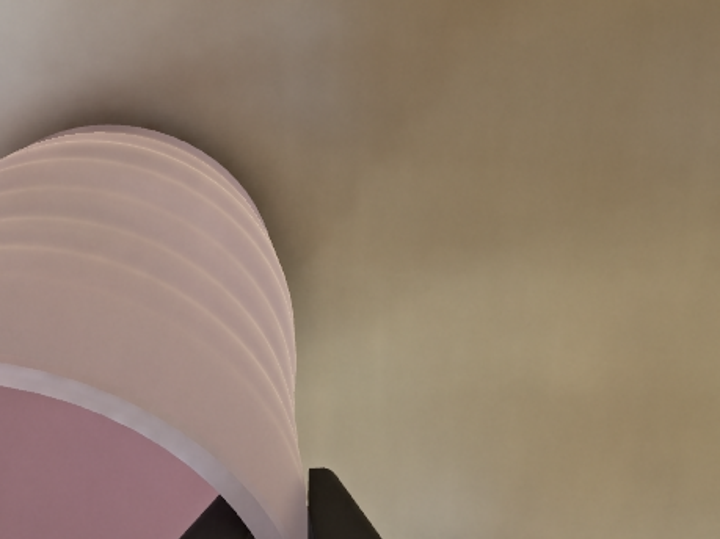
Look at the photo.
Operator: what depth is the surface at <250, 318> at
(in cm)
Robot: 16
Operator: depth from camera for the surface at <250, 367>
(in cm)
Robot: 14
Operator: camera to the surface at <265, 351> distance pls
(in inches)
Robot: 6
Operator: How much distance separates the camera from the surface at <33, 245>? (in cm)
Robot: 14
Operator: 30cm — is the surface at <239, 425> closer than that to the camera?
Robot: Yes
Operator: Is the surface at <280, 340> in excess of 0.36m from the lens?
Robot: No
